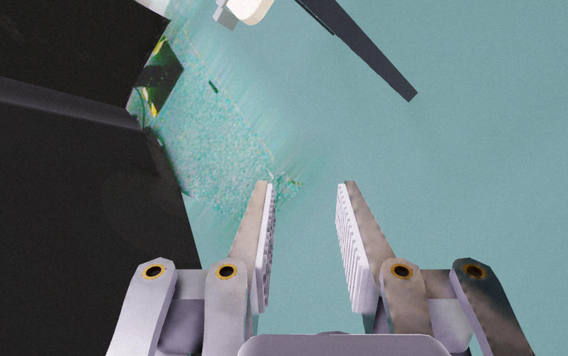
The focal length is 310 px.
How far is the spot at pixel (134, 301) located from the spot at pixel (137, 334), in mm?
10 millimetres.
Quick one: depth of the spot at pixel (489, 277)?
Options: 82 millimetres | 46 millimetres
82 millimetres
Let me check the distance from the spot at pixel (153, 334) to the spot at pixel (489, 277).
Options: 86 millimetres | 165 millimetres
86 millimetres
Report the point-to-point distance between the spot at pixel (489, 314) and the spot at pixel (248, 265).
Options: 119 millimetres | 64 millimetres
64 millimetres
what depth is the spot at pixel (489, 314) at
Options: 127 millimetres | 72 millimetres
72 millimetres
